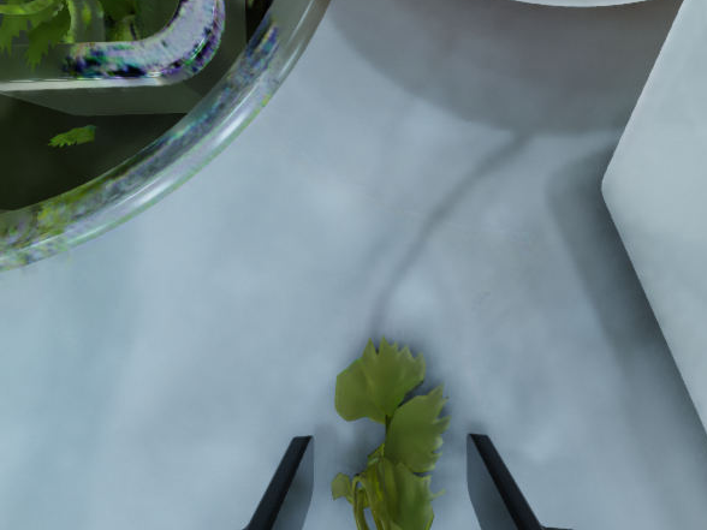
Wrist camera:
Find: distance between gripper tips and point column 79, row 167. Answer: Close to 0.23 m.
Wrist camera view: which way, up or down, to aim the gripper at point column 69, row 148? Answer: I'd say up.
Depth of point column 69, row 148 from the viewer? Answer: Its depth is about 0.14 m.
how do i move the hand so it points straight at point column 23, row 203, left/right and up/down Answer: 0.22 m left and 0.11 m up should do it.
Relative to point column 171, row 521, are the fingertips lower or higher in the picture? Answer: In the picture, the fingertips appear higher than point column 171, row 521.
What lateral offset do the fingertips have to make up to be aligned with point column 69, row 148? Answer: It's 0.19 m left.
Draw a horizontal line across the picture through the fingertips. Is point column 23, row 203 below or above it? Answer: In the picture, point column 23, row 203 is above the fingertips.
